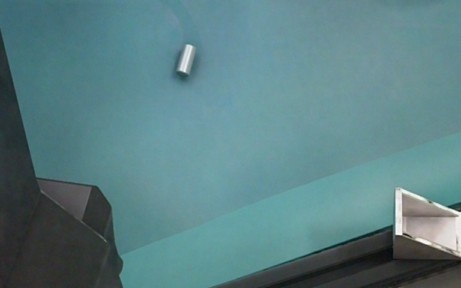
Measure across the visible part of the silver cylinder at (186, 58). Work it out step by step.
Actual span ≈ 1.5 cm
Edge pixels: (181, 76), (190, 45)
Span in the image = √((190 - 181)² + (76 - 45)²) = 32 px
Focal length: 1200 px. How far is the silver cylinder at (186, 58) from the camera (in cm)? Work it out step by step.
Depth = focal length · actual span / span in the image = 1200 · 1.5 / 32 = 56.2 cm
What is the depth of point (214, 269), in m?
0.50
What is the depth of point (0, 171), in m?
0.30
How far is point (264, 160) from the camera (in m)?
0.52
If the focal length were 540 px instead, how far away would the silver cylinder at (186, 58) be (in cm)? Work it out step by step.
Depth = focal length · actual span / span in the image = 540 · 1.5 / 32 = 25.3 cm
